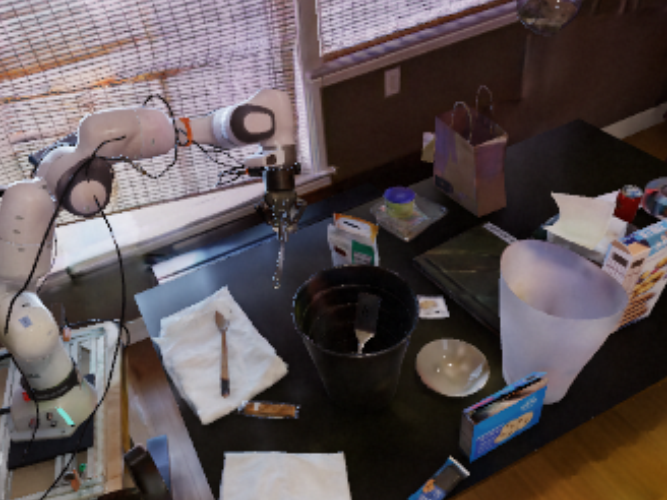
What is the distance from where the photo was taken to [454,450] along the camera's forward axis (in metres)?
1.334

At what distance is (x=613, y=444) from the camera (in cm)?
215.2

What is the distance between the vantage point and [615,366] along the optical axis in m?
1.480

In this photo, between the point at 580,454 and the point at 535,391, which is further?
the point at 580,454

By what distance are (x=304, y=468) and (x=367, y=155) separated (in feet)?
5.455

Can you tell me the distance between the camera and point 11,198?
106.2cm

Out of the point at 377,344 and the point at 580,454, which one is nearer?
the point at 377,344

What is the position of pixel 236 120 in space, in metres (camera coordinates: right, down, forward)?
(-0.213, -0.284, 1.274)

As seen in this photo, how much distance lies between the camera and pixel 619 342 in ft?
5.031

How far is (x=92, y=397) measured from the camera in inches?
55.49

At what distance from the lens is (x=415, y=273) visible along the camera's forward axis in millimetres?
1752

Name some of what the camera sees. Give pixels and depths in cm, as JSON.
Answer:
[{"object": "dark brown chair", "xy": [149, 484], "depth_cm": 104.7}, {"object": "black bucket", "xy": [326, 336], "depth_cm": 146.4}, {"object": "blue snack bar box", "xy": [487, 415], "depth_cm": 122.4}, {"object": "white translucent bin", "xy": [546, 299], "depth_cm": 142.7}, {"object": "brown paper bag", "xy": [474, 143], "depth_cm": 195.5}, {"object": "beige bowl", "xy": [470, 366], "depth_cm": 146.9}]

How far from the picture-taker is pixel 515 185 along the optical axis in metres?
2.035

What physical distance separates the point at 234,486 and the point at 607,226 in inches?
47.99

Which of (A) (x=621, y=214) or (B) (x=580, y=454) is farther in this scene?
(B) (x=580, y=454)

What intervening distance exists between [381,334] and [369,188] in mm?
1232

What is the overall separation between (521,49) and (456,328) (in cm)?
170.5

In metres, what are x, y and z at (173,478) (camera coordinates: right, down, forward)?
(-0.582, 0.830, 2.105)
